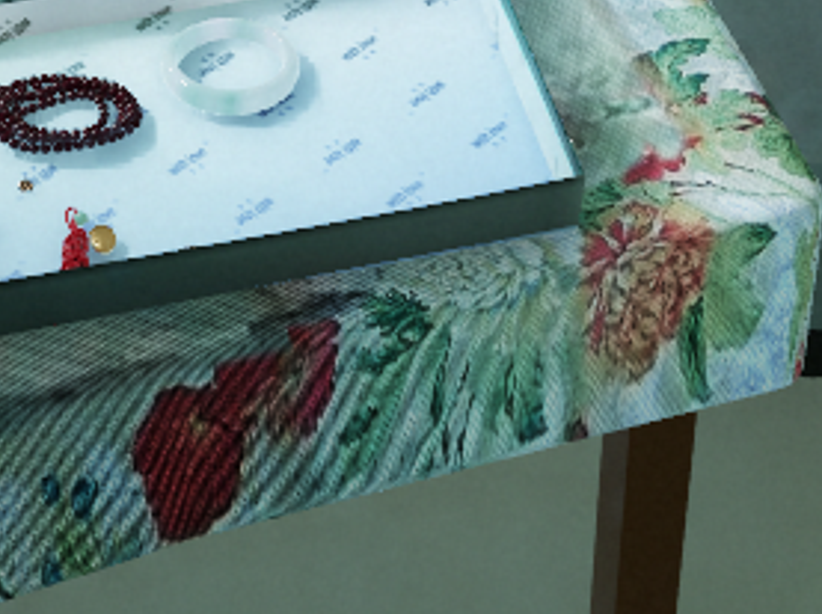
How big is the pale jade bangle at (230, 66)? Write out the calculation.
Actual size ≈ 7.2 cm
Opposite edges: (160, 66), (299, 66)
Size in the image = 299 - 160 = 139 px
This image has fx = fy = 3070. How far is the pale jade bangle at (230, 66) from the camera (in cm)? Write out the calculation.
Depth = focal length * actual size / size in the image = 3070 * 7.2 / 139 = 159.0 cm
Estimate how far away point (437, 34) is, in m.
1.614
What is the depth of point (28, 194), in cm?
153.4
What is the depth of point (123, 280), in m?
1.459
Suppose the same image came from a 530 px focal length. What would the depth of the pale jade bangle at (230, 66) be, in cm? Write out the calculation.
Depth = focal length * actual size / size in the image = 530 * 7.2 / 139 = 27.5 cm
